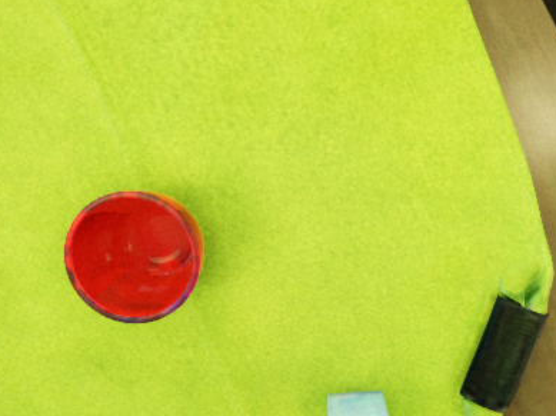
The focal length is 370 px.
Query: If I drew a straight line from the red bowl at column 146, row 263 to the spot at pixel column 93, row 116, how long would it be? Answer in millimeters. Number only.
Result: 64
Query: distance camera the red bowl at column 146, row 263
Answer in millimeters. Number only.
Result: 164
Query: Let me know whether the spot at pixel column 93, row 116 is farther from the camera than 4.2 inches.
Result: yes
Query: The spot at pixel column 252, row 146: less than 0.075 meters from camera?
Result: no
